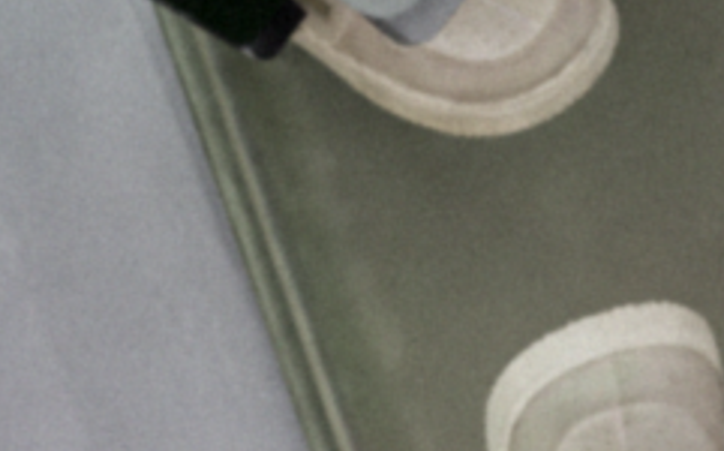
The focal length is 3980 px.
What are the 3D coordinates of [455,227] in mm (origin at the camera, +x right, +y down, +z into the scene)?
(33, 1, 1395)

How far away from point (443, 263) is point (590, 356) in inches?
8.27

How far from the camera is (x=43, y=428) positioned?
1571 millimetres

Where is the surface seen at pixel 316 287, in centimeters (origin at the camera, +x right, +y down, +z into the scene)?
(-1.6, 2.1, 138.3)

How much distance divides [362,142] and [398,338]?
7.3 centimetres

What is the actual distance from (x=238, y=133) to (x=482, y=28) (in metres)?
0.138

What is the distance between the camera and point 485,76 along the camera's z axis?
1295 mm

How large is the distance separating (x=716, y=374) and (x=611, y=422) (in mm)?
42

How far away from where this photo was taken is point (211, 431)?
156.9 cm

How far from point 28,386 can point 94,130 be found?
11.0 centimetres

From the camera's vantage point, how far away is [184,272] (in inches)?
62.63

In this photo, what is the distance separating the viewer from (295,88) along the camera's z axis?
55.58 inches

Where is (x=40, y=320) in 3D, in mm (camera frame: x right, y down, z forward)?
(-128, 38, 1586)

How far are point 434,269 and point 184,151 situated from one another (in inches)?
9.56

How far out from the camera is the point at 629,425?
1.190 metres

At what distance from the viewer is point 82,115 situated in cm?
161.4

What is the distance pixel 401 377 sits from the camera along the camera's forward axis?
1376 mm

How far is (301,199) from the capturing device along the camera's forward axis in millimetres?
1395
